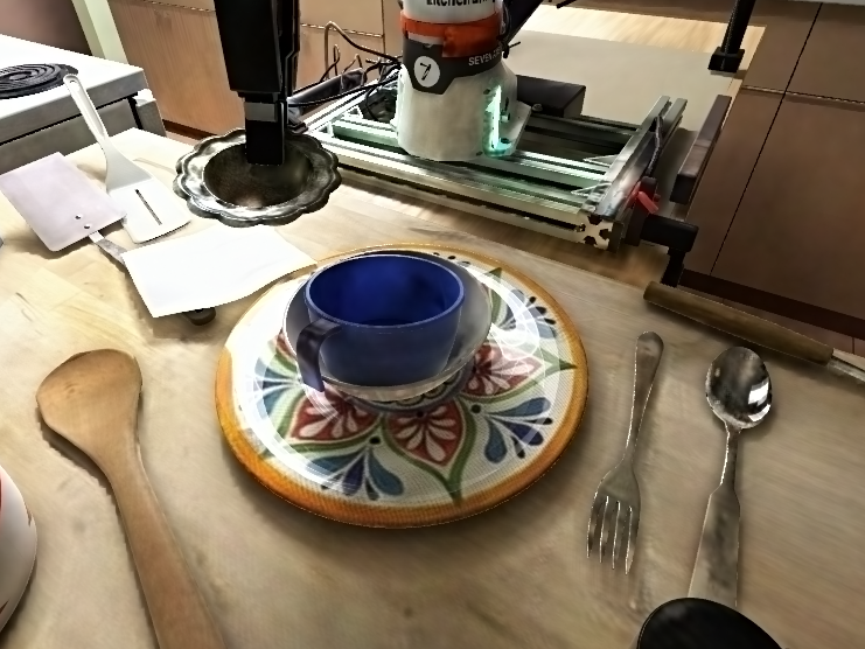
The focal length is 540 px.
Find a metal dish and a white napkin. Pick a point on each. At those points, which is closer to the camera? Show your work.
Metal dish: pixel (235, 193), depth ≈ 32.4 cm
White napkin: pixel (225, 259), depth ≈ 51.7 cm
Comparison: 32.4 < 51.7
Closer: metal dish
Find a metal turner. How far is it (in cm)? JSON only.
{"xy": [54, 210], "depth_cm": 55.7}
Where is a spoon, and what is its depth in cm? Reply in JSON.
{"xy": [747, 378], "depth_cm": 38.2}
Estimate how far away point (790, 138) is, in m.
1.445
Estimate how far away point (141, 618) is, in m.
0.278
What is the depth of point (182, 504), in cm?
32.6
